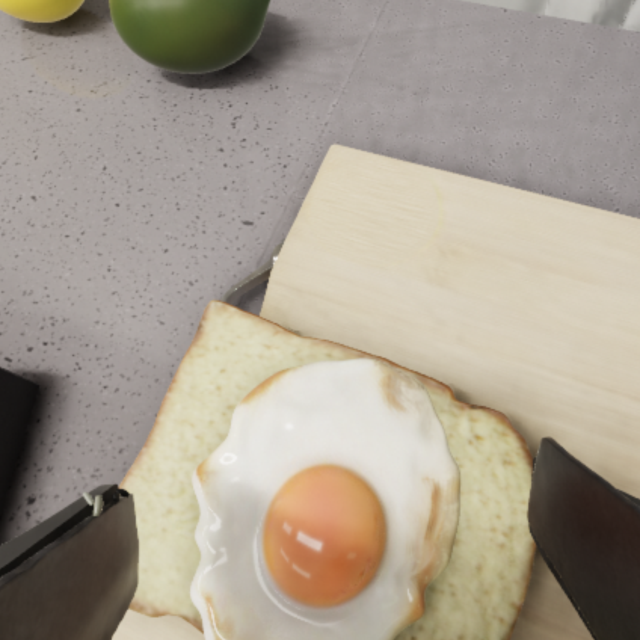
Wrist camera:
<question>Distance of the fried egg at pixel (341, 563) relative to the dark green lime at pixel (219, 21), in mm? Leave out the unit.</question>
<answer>256</answer>
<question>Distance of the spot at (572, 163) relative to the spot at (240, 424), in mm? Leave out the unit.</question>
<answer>212</answer>
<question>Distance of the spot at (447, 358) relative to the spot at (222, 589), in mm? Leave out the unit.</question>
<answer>115</answer>
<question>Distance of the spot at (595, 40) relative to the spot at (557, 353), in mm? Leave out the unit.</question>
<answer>208</answer>
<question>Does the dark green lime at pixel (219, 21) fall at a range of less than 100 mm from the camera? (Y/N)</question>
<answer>N</answer>
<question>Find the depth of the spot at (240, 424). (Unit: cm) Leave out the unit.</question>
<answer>15.8</answer>
